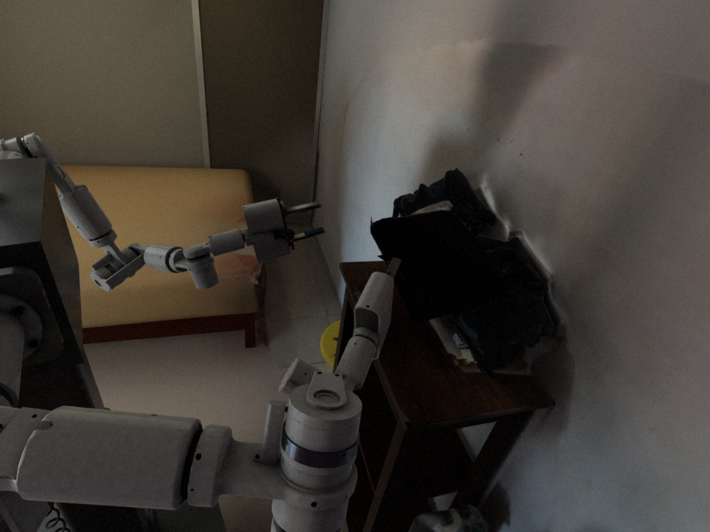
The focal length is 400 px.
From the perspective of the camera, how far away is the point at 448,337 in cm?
101.6

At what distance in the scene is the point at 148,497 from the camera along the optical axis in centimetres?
31.9

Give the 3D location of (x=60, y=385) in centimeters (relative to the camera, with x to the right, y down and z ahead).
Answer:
(-55.0, 22.3, 74.6)

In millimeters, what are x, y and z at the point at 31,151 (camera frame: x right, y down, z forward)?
(-703, -249, 870)

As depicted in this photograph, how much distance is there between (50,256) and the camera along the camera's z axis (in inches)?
21.94

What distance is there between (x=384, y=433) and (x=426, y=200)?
0.75 meters

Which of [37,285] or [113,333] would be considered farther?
[113,333]

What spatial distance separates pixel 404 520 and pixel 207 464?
1.42 metres

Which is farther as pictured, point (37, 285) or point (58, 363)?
point (58, 363)

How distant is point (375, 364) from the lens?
1060 mm

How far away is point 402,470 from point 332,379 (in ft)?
2.40

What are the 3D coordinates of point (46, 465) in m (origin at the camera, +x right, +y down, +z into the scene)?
(-0.238, 0.155, 0.309)

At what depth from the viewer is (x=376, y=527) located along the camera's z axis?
115.5 centimetres

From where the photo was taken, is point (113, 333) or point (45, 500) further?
point (113, 333)

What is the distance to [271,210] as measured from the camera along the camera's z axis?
978 mm

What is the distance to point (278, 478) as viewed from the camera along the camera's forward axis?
0.34 meters

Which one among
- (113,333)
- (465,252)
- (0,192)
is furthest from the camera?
(113,333)

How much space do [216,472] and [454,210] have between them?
939 millimetres

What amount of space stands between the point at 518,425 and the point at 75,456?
38.73 inches

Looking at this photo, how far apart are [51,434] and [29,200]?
16.93 inches

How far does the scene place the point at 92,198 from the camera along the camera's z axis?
0.99 metres

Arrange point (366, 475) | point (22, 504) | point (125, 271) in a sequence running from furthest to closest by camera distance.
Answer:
1. point (366, 475)
2. point (125, 271)
3. point (22, 504)

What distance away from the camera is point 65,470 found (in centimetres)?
31.0
